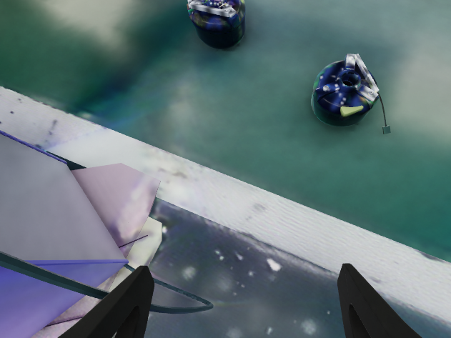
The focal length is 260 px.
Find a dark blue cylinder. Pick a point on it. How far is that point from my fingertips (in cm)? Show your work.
Where the fingertips would meet: at (244, 273), depth: about 11.0 cm
Dark blue cylinder: at (335, 94), depth: about 25.1 cm
Ahead = object depth - fingertip depth = 25.1 - 11.0 = 14.1 cm
Right of the fingertips: about 8.0 cm
Down from the fingertips: about -12.9 cm
Straight-line distance = sqrt(ahead^2 + right^2 + down^2) = sqrt(14.1^2 + 8.0^2 + (-12.9)^2) = 20.7 cm
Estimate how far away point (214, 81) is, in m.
0.306
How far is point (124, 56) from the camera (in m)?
0.320
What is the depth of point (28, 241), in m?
0.159
